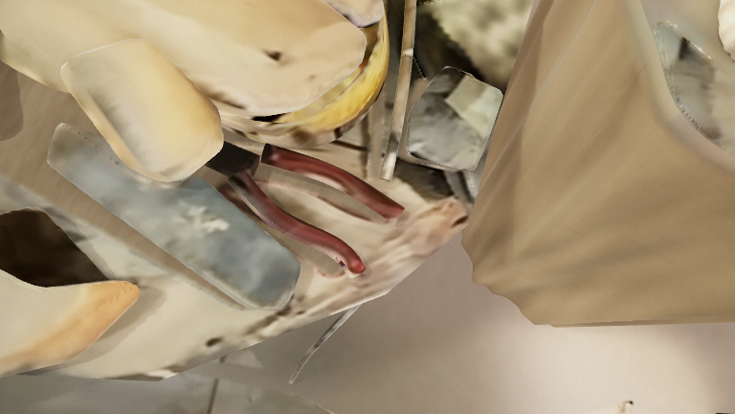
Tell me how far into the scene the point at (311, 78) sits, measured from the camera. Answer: ~32.9 centimeters
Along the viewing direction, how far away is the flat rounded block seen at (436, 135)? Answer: ~39.7 centimeters
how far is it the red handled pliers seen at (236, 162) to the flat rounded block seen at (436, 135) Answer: ~15.5 centimeters
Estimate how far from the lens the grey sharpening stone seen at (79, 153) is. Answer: ~36.1 centimeters
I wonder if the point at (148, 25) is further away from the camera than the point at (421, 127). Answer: No
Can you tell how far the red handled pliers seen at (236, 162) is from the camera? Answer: ~36.9 centimeters
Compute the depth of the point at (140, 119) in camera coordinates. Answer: ~31.6 centimeters
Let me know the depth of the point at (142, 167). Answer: ~33.7 centimeters
